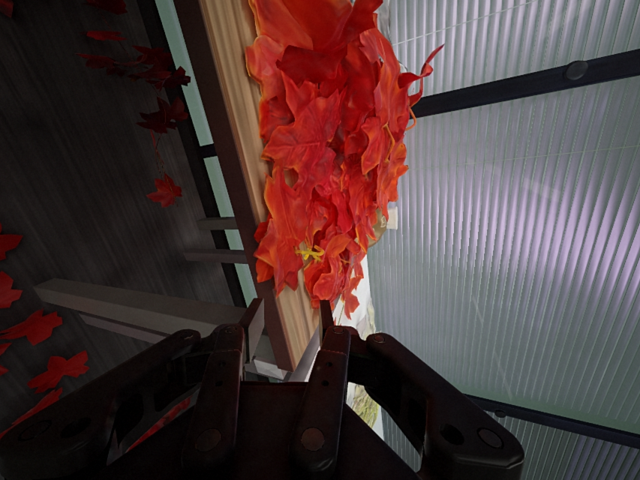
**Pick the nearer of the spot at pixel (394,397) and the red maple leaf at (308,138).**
I'd say the spot at pixel (394,397).

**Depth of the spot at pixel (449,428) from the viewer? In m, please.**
0.068 meters.

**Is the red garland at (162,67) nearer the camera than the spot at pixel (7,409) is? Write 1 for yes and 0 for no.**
0

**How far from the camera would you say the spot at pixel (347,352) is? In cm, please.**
Maybe 9.7 centimeters.

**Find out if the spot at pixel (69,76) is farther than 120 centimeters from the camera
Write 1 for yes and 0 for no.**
0

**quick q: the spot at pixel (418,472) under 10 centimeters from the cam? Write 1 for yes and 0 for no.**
1

